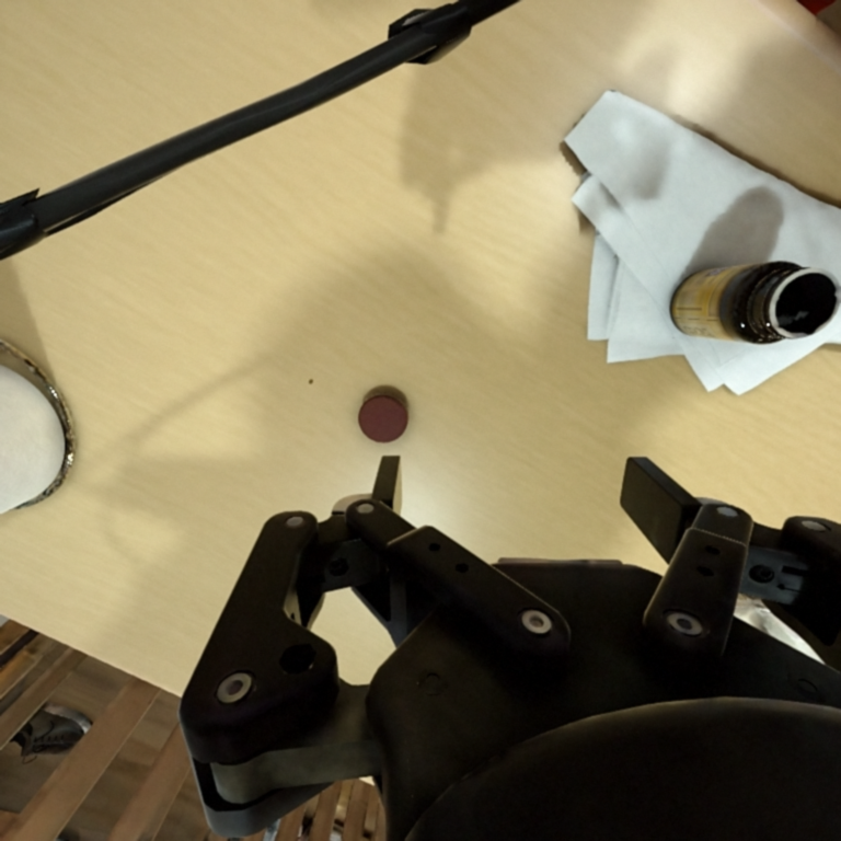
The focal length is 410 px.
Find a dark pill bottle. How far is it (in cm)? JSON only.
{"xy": [699, 309], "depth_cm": 25.8}
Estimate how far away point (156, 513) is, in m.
0.368
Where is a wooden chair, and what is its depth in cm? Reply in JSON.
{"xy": [138, 694], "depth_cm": 56.2}
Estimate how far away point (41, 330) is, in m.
0.326
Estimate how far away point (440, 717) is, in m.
0.062
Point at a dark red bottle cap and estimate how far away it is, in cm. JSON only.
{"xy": [382, 416], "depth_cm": 32.4}
